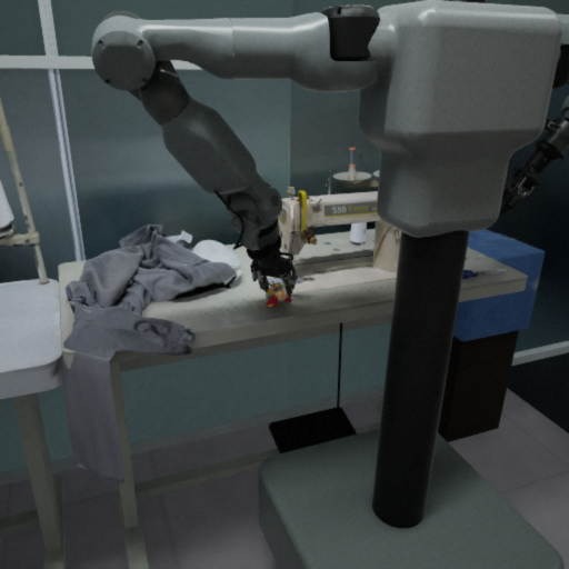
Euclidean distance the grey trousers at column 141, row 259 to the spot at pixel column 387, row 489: 0.82 m.
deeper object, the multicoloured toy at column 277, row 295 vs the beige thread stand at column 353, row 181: The beige thread stand.
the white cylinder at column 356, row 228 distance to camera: 1.67 m.
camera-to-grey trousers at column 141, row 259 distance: 1.37 m.
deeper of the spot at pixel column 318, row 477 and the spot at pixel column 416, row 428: The spot at pixel column 318, row 477.
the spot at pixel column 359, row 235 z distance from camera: 1.67 m.
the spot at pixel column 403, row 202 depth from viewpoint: 0.96 m.
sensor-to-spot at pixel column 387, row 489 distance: 1.26 m.
